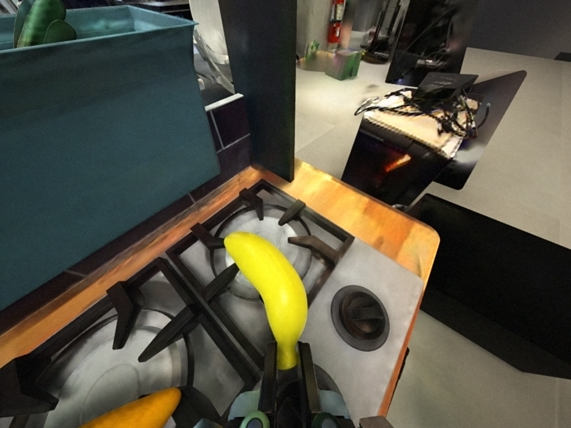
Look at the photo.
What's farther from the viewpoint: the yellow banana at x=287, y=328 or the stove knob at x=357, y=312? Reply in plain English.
The stove knob, I'd say.
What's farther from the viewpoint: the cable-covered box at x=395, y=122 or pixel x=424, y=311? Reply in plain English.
Pixel x=424, y=311, I'd say.
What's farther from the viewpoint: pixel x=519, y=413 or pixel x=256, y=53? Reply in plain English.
Pixel x=519, y=413, I'd say.
